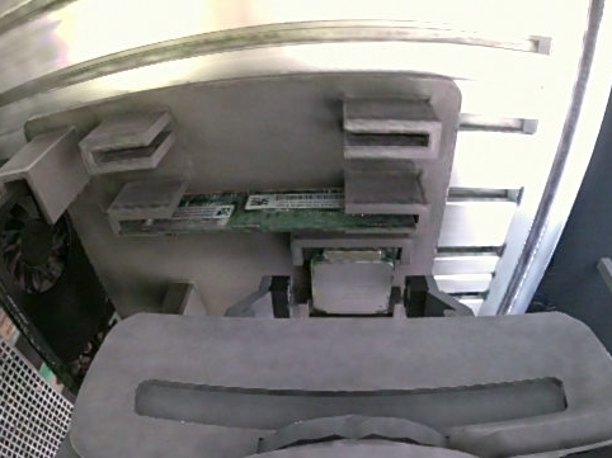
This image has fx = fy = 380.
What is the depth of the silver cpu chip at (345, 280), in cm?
19.5
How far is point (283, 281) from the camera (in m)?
0.183
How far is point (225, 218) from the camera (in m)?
0.157
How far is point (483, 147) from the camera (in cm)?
16.5
